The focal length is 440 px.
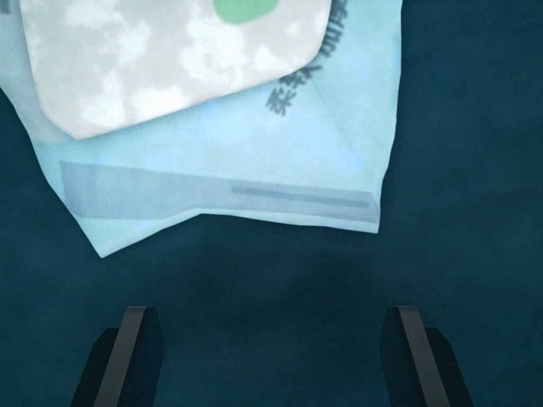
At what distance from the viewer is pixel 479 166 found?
0.529 ft

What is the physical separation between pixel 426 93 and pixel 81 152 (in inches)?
4.51

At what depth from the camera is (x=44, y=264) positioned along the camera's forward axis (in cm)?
16.6

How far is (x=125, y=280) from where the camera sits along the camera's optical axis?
16.9cm

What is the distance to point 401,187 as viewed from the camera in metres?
0.162

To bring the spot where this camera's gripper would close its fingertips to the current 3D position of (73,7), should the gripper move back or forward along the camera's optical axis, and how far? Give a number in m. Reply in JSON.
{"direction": "back", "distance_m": 0.020}

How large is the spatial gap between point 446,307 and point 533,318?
37mm

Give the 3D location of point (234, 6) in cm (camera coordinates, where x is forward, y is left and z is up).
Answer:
(10.5, 0.9, 4.7)

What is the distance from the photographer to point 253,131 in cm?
12.2

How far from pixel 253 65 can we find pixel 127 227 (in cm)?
6.2

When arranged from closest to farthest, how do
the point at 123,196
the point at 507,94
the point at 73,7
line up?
the point at 73,7 < the point at 123,196 < the point at 507,94

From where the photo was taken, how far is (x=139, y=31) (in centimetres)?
10.5

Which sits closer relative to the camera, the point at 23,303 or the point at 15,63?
the point at 15,63

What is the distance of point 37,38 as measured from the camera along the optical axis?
0.105 m

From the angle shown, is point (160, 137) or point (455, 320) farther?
point (455, 320)

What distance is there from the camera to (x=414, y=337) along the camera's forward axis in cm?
10.9

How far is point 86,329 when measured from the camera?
0.173 m

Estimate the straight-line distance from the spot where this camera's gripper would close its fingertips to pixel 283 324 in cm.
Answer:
5.3

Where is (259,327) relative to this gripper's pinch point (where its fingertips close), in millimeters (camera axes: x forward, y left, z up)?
(51, 5, -14)

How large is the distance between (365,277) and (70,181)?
4.34 inches

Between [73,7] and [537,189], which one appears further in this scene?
[537,189]

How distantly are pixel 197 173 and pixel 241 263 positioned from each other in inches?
2.09

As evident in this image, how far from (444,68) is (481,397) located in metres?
0.136

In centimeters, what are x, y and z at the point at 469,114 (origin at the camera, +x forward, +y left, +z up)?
(15.6, -7.0, 3.2)

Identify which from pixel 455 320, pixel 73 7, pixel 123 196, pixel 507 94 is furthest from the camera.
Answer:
pixel 455 320

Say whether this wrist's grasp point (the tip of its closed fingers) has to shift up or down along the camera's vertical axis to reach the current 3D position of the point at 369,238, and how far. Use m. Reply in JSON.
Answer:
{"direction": "up", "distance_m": 0.022}

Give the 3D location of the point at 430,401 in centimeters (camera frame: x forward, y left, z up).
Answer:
(9.6, -3.5, -4.3)
